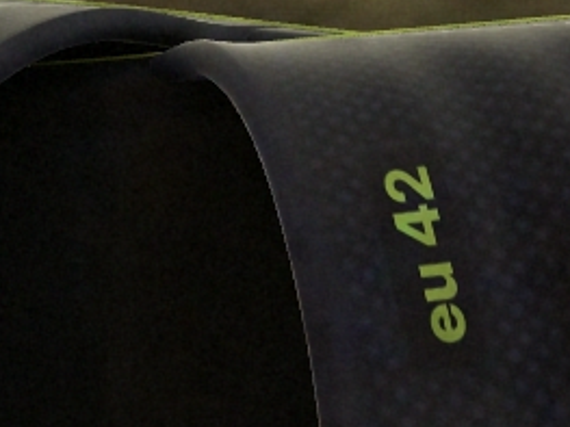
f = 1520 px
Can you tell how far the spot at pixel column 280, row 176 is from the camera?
about 0.162 metres
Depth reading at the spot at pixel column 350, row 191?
about 0.161 metres
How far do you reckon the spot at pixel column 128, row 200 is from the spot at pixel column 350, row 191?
about 0.058 metres
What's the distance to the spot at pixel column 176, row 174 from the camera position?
about 0.210 metres
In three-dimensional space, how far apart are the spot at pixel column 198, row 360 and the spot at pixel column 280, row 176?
about 0.057 metres
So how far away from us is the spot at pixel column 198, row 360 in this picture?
about 0.212 metres
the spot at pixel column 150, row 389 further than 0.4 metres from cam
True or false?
false
